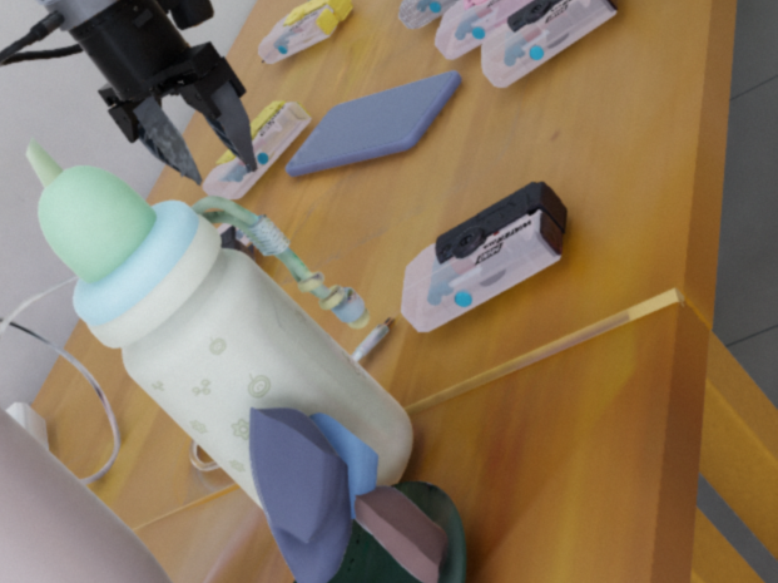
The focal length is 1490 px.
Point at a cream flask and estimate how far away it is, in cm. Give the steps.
Position in the image: (229, 342)
Edge pixels: (139, 384), (286, 237)
Apparent size = sqrt((286 - 139)^2 + (384 - 237)^2) = 208 px
Real size ≈ 9.8 cm
Distance = focal length * real size / apparent size = 1490 * 9.8 / 208 = 70.2 cm
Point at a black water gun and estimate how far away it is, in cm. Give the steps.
Position in the image: (516, 240)
Edge pixels: (400, 304), (567, 208)
Apparent size = sqrt((567 - 400)^2 + (304 - 208)^2) = 193 px
Real size ≈ 10.0 cm
Distance = focal length * real size / apparent size = 1490 * 10.0 / 193 = 77.2 cm
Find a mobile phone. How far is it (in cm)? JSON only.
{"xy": [407, 110], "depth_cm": 103.4}
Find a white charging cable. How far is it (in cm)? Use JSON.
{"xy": [13, 314], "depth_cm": 90.8}
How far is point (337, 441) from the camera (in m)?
0.635
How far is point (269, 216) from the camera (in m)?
1.103
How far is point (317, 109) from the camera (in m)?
1.209
